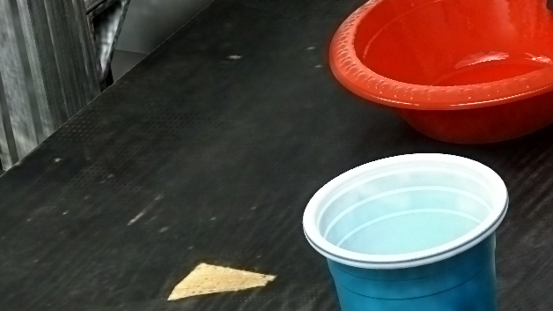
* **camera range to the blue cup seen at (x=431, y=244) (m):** 1.69
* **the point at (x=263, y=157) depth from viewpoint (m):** 1.97
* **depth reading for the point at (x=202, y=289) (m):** 1.85
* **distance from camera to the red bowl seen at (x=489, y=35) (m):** 2.02
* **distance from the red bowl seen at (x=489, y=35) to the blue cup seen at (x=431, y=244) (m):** 0.35
